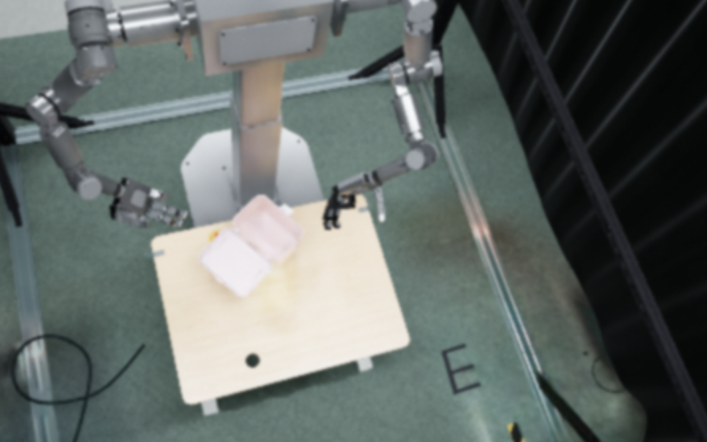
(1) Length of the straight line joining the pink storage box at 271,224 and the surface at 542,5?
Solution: 1.44m
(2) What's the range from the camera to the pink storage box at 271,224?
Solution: 2.49m
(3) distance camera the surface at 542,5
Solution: 2.81m
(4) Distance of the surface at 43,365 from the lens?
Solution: 2.73m
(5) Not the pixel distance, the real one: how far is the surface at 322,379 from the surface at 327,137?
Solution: 1.15m
